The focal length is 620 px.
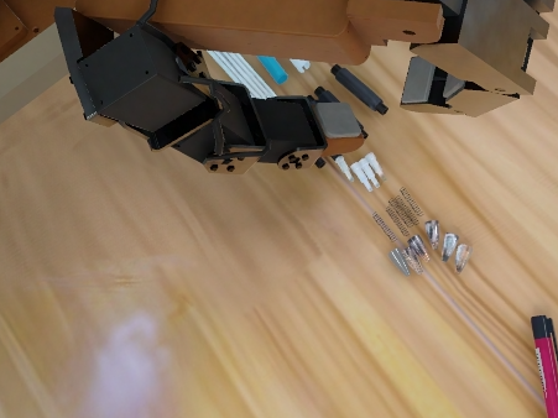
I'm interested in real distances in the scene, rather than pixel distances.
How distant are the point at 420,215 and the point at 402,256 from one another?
3.1 cm

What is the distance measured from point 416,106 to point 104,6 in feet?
0.585

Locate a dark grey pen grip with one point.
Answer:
(340, 74)

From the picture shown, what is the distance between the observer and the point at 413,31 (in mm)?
222

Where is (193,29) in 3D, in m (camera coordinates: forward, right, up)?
(0.253, -0.034, 0.072)

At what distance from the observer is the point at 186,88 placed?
10.26 inches

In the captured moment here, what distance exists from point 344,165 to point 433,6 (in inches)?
8.02

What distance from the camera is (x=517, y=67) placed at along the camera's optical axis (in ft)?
0.836

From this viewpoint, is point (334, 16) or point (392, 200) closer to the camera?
point (334, 16)

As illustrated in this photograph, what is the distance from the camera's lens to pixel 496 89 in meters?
0.273

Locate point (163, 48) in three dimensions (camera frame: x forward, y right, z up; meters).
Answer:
(0.256, -0.047, 0.065)

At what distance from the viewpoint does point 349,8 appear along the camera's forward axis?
0.220 metres

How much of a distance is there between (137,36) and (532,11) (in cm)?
16.0

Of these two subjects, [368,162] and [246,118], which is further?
[368,162]

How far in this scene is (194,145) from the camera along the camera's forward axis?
29.4cm

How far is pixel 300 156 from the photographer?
33.8 centimetres

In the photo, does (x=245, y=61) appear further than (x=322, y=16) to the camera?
Yes

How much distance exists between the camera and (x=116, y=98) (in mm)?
246
